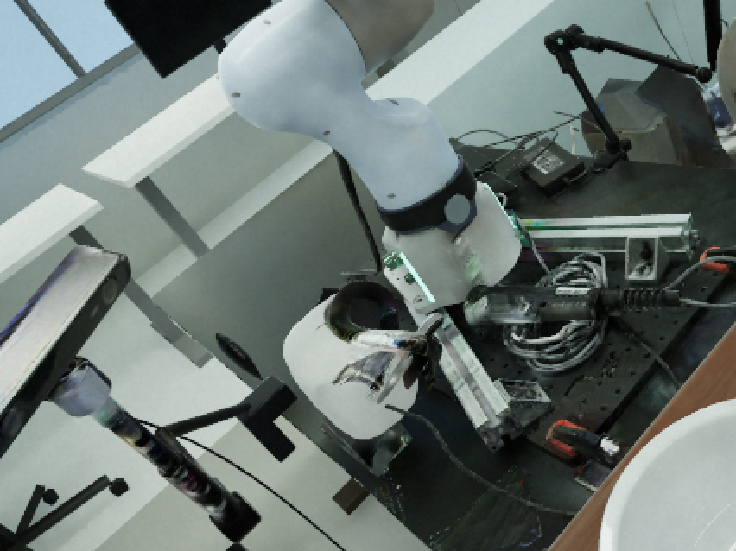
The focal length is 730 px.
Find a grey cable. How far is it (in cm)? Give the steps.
Position in the image: (531, 351)
Edges: (508, 350), (599, 344)
Size in pixels = √((599 - 508)² + (350 - 344)²) = 91 px
True size ≈ 10.1 cm
Depth = focal length · true size / size in pixels = 730 · 10.1 / 91 = 81.0 cm
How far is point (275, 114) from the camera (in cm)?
72.3
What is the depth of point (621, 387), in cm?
72.8
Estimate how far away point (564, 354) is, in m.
0.781
